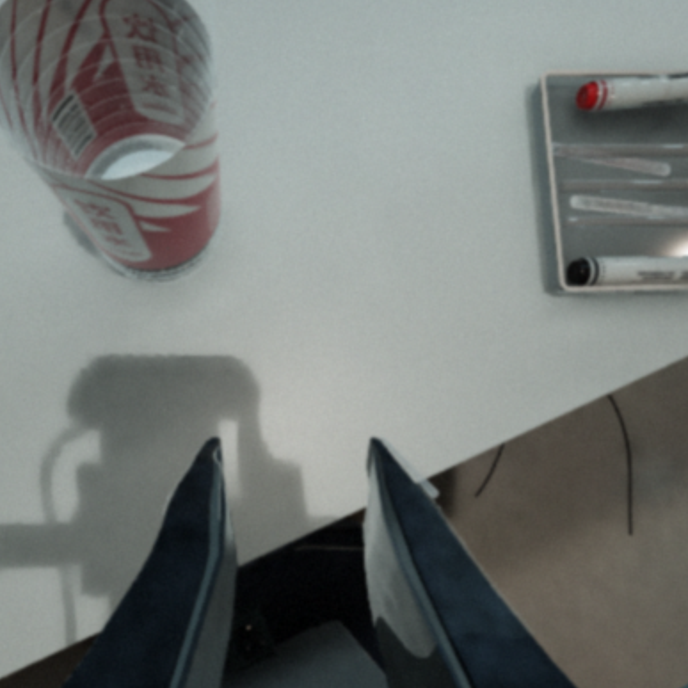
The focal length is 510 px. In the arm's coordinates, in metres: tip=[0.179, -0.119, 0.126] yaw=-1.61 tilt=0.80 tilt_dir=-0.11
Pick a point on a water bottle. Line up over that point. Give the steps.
Water bottle: at (66, 11)
Going straight down, the gripper lands at: (257, 426)
Offset right in the picture ~ -0.042 m
Offset up in the picture ~ 0.076 m
Picture right, in the arm's axes = (cos(yaw), sin(yaw)) = (cos(-1.61), sin(-1.61)) = (-0.039, -0.999)
Picture up, in the arm's axes = (-sin(yaw), cos(yaw)) = (0.999, -0.039)
Move = offset right * picture right + offset up * picture up = -0.042 * (-0.039, -0.999) + 0.076 * (0.999, -0.039) = (0.078, 0.039) m
New position = tip + move = (0.179, -0.119) + (0.078, 0.039) = (0.257, -0.080) m
Length of the move = sqrt(0.078**2 + 0.039**2) = 0.087 m
Lined up to begin with (within 0.02 m)? 0.087 >= 0.02, so no
